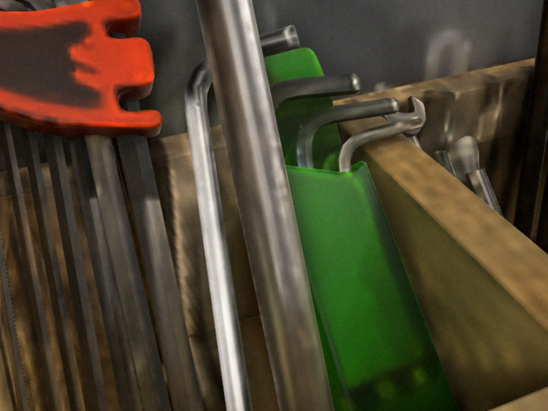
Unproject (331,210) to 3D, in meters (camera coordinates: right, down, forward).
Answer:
(0.016, 0.001, 0.135)

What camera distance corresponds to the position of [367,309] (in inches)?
5.19

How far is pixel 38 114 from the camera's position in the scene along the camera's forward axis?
10.2 cm

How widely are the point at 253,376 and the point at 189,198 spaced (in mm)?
74

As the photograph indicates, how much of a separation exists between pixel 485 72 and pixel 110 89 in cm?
15.0

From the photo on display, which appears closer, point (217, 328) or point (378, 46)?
point (217, 328)

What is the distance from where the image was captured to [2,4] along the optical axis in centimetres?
11.2

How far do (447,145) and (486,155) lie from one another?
0.075ft

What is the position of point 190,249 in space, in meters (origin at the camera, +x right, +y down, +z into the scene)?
(-0.031, 0.016, 0.181)

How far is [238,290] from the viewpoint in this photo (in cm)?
20.1

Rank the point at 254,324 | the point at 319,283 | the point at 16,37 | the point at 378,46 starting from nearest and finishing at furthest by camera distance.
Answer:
the point at 16,37 < the point at 319,283 < the point at 378,46 < the point at 254,324

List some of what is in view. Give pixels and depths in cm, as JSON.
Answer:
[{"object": "long hex key", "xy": [210, 197], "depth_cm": 14.7}, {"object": "long metal rod", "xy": [259, 134], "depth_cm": 11.5}]

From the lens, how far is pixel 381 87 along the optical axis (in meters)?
0.19

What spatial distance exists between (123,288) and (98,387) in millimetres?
21

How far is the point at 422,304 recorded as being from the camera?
144mm

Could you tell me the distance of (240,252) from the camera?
0.623 ft

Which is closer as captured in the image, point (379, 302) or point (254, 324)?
point (379, 302)

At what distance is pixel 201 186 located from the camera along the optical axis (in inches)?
5.83
